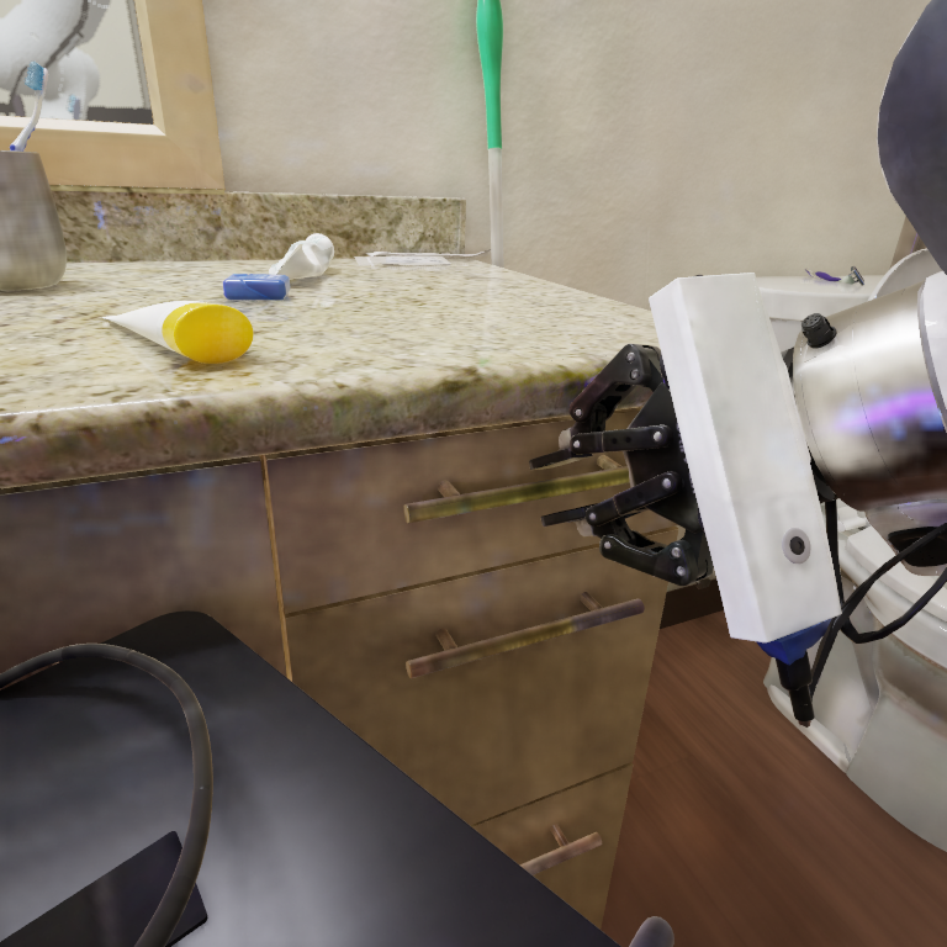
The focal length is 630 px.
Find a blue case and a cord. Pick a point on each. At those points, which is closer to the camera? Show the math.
Blue case: pixel (278, 292), depth: about 53.8 cm
Cord: pixel (185, 871), depth: about 15.5 cm
Compare the depths: 15.5 < 53.8
Closer to the camera: cord
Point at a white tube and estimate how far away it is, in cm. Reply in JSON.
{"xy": [194, 334], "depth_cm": 34.2}
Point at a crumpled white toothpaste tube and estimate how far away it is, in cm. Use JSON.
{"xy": [316, 262], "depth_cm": 65.0}
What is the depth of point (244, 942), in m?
0.194
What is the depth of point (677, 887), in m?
0.922
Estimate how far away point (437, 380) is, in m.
0.356
